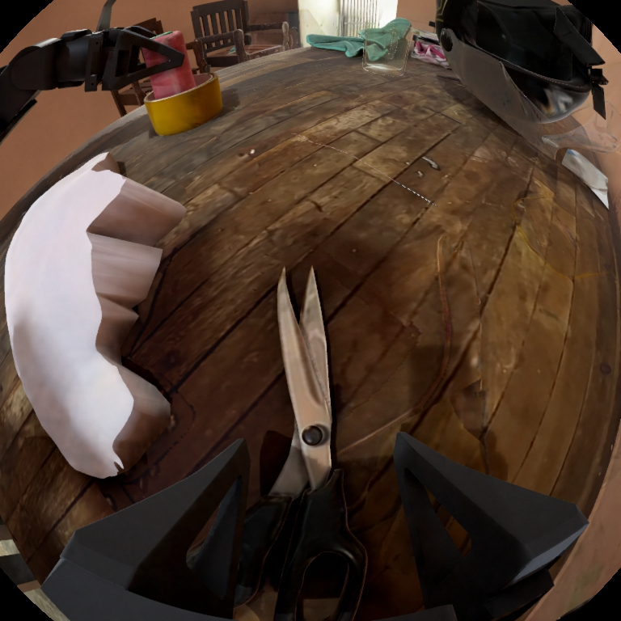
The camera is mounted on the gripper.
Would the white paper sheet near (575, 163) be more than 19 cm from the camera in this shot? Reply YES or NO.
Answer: YES
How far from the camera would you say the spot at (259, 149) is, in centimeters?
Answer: 21.8 cm
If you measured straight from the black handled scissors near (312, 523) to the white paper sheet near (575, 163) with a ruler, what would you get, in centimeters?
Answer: 56.6 cm
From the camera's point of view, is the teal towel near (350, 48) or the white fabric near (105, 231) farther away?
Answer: the teal towel
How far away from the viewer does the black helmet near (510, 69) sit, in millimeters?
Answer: 171 mm
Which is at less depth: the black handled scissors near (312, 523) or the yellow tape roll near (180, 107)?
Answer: the black handled scissors
